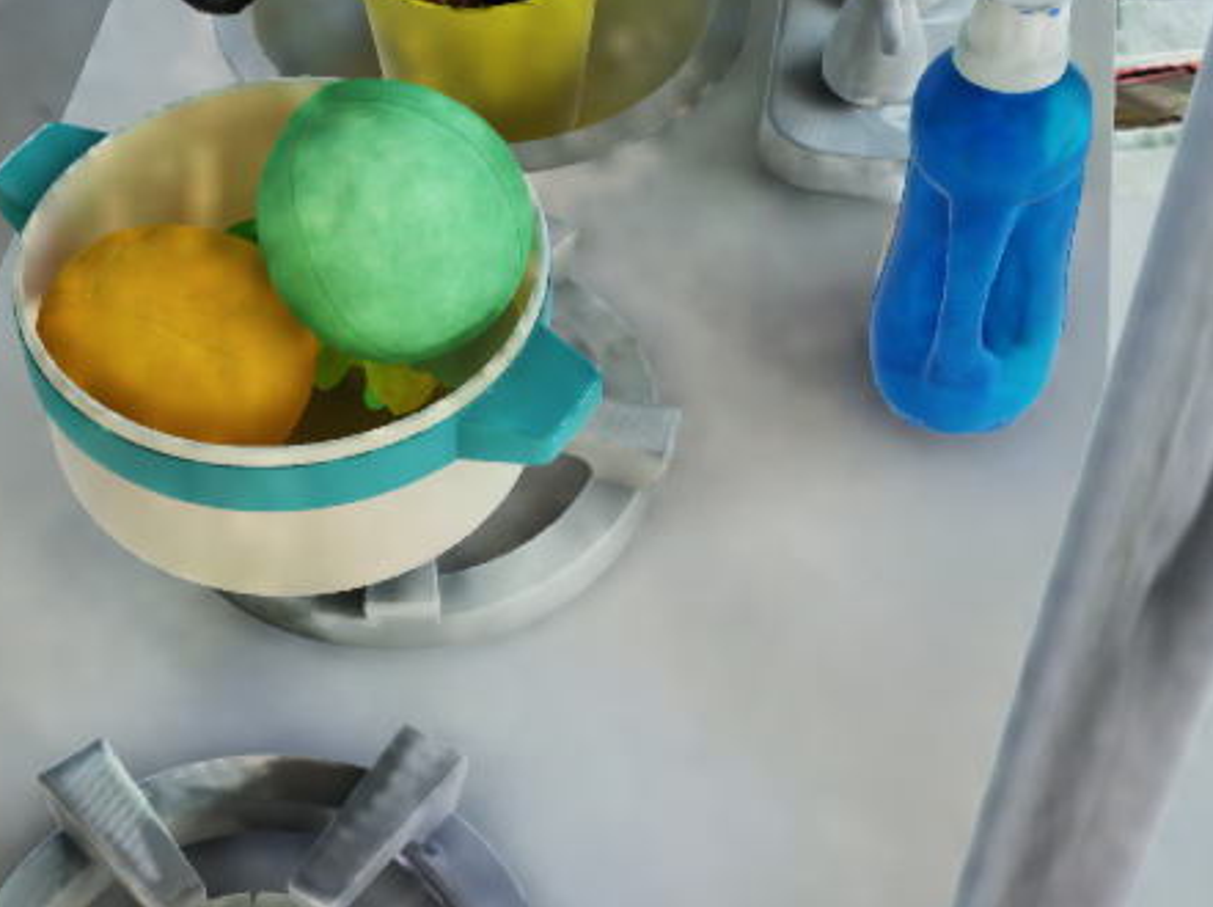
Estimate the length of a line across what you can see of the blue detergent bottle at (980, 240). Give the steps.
True size ≈ 4.3 cm
Opposite edges: (891, 227), (1072, 254)
Size in pixels = √((1072 − 891)² + (254 − 227)²) = 183 px
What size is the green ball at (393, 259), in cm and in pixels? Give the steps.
True size ≈ 6.4 cm
Opposite edges: (393, 79), (393, 362)
Size in pixels = 362 − 79 = 283 px
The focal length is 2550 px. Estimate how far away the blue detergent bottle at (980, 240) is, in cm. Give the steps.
Distance = focal length × true size / size in pixels = 2550 × 4.3 / 183 = 59.9 cm
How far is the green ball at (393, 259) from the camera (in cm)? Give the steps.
Distance = focal length × true size / size in pixels = 2550 × 6.4 / 283 = 57.7 cm
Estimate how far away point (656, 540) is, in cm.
63.8
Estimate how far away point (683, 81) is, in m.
0.75
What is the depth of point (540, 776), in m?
0.59
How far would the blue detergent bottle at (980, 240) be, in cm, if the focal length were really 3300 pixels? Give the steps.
Distance = focal length × true size / size in pixels = 3300 × 4.3 / 183 = 77.5 cm
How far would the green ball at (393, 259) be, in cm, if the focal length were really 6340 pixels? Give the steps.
Distance = focal length × true size / size in pixels = 6340 × 6.4 / 283 = 143.4 cm
